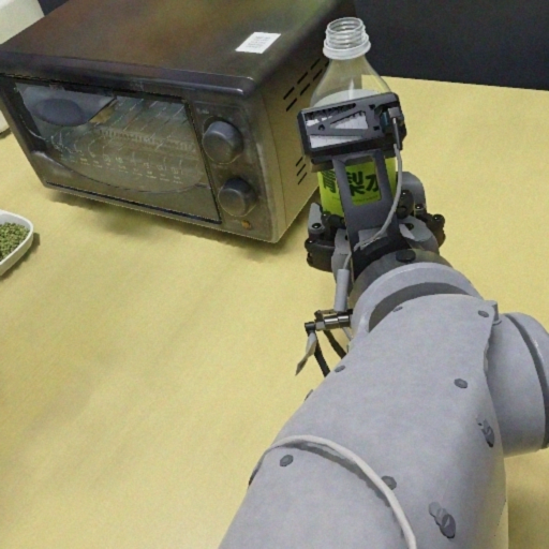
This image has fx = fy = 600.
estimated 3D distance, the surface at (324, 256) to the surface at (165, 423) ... 8.0 inches
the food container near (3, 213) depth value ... 29.7 inches
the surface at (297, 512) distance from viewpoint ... 7.5 inches
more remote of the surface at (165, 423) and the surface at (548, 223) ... The surface at (548, 223)
